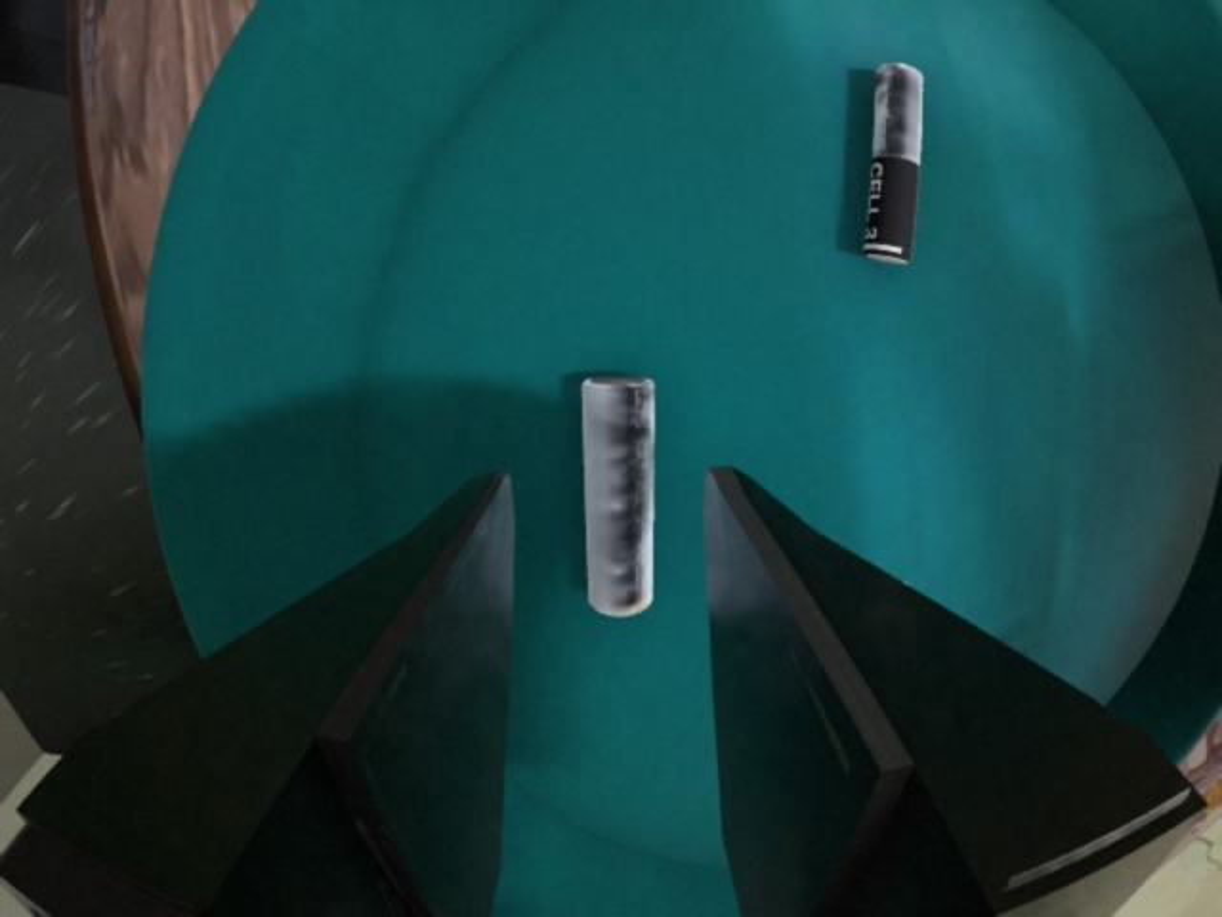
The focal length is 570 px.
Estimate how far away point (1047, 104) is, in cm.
9.6
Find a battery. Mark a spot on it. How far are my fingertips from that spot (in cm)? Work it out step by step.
Where the fingertips would meet: at (613, 538), depth ~ 9.8 cm
Battery: at (629, 436), depth ~ 10.6 cm
Forward = object depth - fingertip depth = 10.6 - 9.8 = 0.8 cm
Right of the fingertips ~ 0.3 cm
Down from the fingertips ~ -1.8 cm
Total distance = sqrt(forward**2 + right**2 + down**2) = sqrt(0.8**2 + 0.3**2 + (-1.8)**2) = 2.0 cm
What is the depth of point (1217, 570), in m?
0.12
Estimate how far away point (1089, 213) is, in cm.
10.4
